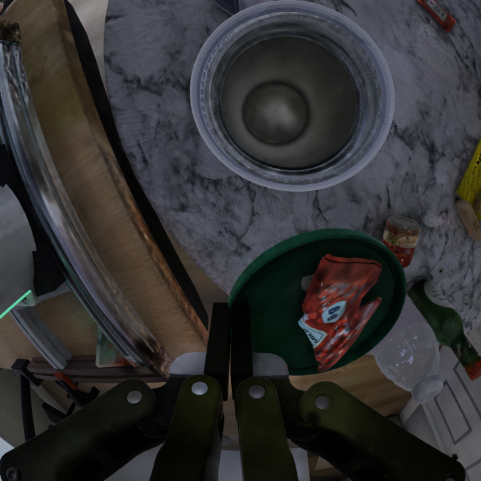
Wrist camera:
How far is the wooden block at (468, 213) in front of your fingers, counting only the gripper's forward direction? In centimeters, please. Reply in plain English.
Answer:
The fingertips would draw level with the wooden block at (468, 213) after a forward move of 14.9 centimetres.
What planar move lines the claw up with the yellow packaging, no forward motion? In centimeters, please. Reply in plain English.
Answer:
To aim the arm at the yellow packaging, jog it 33.5 centimetres to the right and 8.5 centimetres up.
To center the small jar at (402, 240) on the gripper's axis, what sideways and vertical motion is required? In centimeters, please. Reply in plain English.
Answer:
To line the gripper up with the small jar at (402, 240) in its own frame, it should move 18.8 centimetres to the right and 2.7 centimetres down.
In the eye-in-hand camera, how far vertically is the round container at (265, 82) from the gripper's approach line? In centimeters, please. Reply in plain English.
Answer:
To bring the jaws onto the round container vertically in the wrist view, the gripper should travel 12.6 centimetres up.
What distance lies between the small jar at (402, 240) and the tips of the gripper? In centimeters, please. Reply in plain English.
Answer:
The Euclidean distance from the gripper fingertips to the small jar at (402, 240) is 23.4 centimetres.
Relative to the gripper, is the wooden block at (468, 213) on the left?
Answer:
no
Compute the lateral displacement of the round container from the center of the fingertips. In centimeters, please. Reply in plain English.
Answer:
In the left-right direction, the round container is displaced from the claw by 2.7 centimetres to the right.
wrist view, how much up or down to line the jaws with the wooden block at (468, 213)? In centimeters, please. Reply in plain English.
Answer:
On the wrist cam picture, the wooden block at (468, 213) is away from where the fingers aim, vertically, by 0.8 centimetres up.
